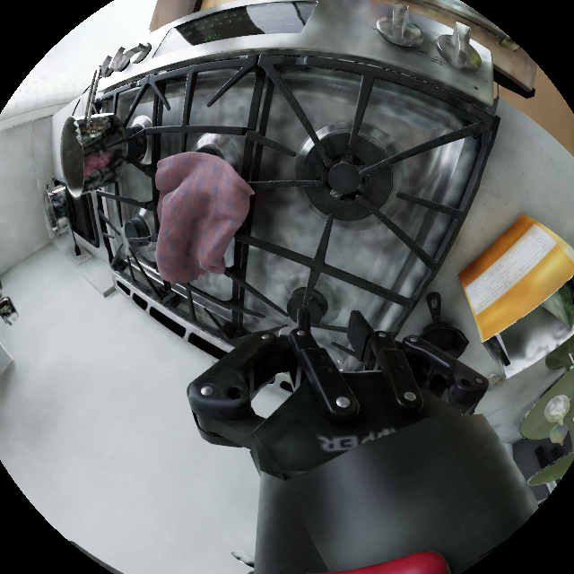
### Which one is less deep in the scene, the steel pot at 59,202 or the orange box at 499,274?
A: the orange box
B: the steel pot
A

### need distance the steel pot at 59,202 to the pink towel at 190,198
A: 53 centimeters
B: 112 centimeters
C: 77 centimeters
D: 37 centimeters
C

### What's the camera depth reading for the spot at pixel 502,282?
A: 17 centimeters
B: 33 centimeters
A

